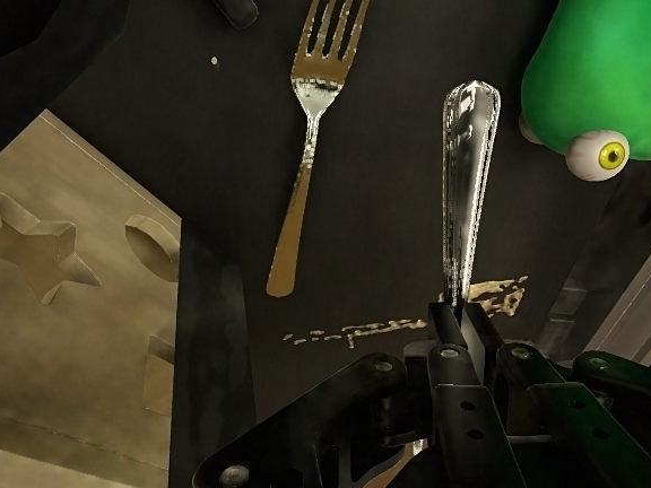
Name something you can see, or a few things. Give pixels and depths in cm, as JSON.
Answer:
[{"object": "green toy", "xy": [591, 77], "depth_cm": 17.9}, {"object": "silver fork", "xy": [478, 128], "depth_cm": 13.4}]

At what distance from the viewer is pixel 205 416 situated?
0.165 metres

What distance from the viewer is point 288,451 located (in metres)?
0.088

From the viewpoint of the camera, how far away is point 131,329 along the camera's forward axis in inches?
6.31

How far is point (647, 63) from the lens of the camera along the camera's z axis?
177 millimetres

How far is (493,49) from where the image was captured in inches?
8.58

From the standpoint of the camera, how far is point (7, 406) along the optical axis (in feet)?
0.364

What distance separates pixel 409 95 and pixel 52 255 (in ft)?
0.621

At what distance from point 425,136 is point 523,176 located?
78 mm

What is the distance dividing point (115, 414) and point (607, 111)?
211mm

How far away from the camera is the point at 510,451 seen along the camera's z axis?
0.258ft

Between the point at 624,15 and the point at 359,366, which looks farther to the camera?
the point at 624,15

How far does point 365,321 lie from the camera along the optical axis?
323mm

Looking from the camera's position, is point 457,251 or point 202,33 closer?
point 457,251

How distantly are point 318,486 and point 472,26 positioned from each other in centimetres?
20.7

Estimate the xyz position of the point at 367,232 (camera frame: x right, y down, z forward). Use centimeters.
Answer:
(2.6, -0.7, 27.3)

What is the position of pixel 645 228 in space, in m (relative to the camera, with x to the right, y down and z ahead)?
(0.380, -0.018, 0.512)

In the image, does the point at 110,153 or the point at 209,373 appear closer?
the point at 209,373
